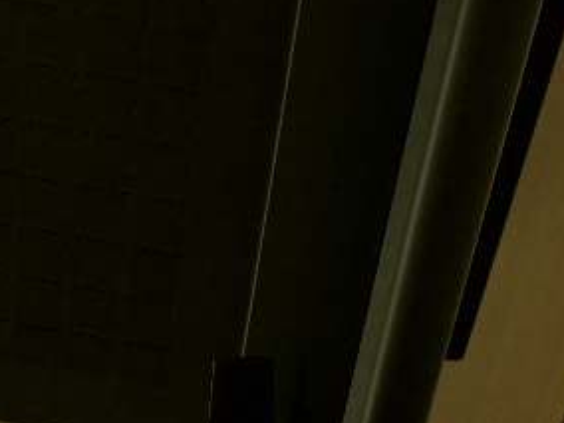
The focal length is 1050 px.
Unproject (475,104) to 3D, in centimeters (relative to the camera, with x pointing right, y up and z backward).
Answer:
(1.3, 0.7, -7.0)

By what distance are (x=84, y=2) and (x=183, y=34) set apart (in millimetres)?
30

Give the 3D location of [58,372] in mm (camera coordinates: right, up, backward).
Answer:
(-79, -57, -367)

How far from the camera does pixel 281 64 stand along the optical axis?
31.1cm

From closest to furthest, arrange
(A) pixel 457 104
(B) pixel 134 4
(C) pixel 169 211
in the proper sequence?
(A) pixel 457 104 < (B) pixel 134 4 < (C) pixel 169 211

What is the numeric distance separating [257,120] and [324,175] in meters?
0.18

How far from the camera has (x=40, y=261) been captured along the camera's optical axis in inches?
13.66

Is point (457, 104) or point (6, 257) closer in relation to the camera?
point (457, 104)

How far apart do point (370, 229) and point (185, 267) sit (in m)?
0.26

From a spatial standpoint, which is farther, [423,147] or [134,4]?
[134,4]

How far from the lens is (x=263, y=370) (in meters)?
0.14

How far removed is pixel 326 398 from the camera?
105 millimetres

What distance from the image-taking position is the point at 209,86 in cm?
31.6

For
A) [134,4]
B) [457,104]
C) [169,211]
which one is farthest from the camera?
[169,211]

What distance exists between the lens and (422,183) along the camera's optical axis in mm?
74

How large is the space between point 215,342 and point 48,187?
0.08 m

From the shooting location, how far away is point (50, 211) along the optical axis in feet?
1.11

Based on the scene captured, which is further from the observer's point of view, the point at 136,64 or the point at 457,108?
the point at 136,64

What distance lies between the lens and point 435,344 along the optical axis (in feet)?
0.26

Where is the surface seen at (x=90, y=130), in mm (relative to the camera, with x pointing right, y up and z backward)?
(-59, 25, -325)

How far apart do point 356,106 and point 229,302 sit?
238mm

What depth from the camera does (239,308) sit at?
35.0cm
